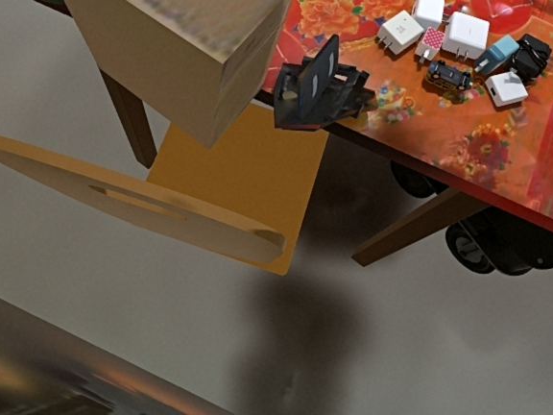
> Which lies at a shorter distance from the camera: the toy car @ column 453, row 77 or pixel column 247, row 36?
Pixel column 247, row 36.
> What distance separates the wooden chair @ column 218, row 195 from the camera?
92.5 cm.
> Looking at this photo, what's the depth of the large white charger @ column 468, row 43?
66.8 cm.
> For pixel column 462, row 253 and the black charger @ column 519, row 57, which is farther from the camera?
Pixel column 462, row 253.
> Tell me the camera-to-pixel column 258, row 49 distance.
47.5 cm.
